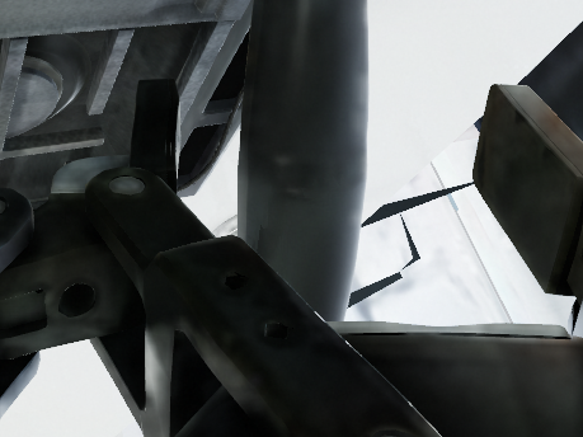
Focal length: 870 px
What's the camera depth reading for the black cooking spoon located at (319, 83)? [inches] Roughly is fine. Digits only. -> 7
Does the spot at pixel (339, 37) appear closer to the camera than the spot at pixel (410, 36) in this picture? Reply YES or NO. -> YES
Pick the farther one: the spot at pixel (137, 334) or the spot at pixel (288, 62). -> spot at pixel (288, 62)
Quick one: depth of the spot at pixel (288, 402)? [inches] Roughly is fine. Digits only. -> 3
Need to know if the spot at pixel (64, 61) is further from the camera than the spot at pixel (474, 52). Reply YES or NO. -> NO
The black cooking spoon located at (319, 83) and the spot at pixel (474, 52): distance? [inches] Roughly is fine. Digits only. -> 23
